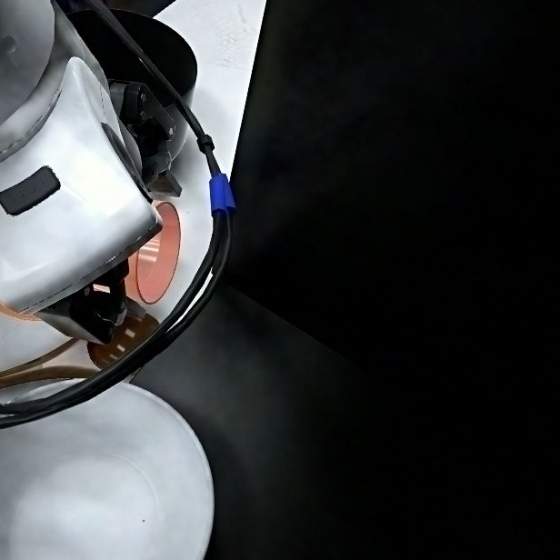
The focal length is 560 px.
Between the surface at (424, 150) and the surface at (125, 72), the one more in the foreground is the surface at (424, 150).
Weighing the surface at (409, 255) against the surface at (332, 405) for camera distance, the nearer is the surface at (409, 255).
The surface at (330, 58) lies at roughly 205 mm from the camera.
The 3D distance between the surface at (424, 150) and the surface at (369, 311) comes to 113 mm.
